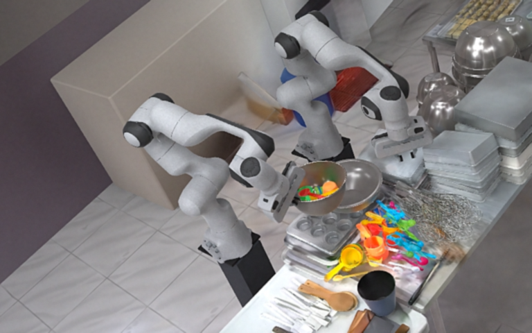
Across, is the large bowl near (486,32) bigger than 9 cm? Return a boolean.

True

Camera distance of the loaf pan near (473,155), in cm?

248 cm.

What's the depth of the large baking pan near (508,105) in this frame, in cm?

256 cm.

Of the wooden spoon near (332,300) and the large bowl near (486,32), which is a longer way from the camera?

The large bowl.

